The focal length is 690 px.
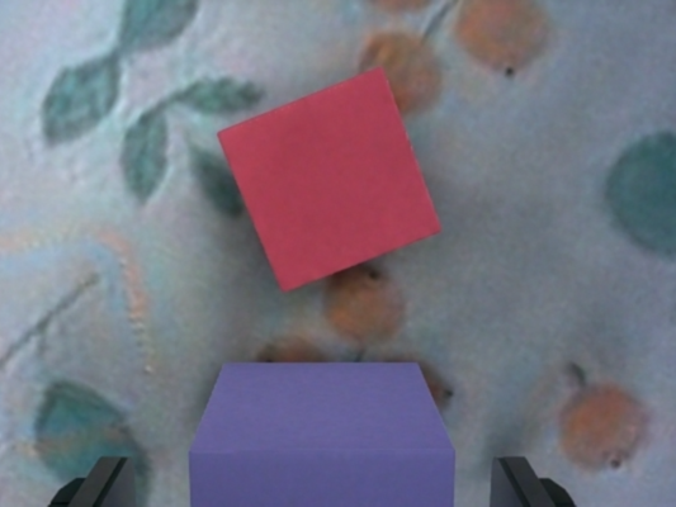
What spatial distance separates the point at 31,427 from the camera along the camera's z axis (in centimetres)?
18.1

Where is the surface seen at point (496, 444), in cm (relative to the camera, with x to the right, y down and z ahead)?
(4.2, 5.1, 18.5)

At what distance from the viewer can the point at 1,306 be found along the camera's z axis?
0.175 metres

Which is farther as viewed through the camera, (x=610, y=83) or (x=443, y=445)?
(x=610, y=83)

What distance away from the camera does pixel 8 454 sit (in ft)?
0.597

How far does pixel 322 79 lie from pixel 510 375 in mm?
90

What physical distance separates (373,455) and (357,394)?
28 millimetres

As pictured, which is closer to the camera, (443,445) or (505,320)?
(443,445)

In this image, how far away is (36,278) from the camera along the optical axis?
17.4 cm

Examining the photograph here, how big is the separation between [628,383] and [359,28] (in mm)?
114

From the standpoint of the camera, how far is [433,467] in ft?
0.428

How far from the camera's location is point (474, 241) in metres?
0.174

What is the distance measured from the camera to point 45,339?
0.579 ft

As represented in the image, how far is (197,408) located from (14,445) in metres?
0.050

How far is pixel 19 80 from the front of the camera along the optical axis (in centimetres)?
16.5

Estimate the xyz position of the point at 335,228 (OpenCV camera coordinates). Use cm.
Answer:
(-0.1, -0.5, 13.7)

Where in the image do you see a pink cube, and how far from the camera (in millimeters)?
(312, 218), 137 millimeters
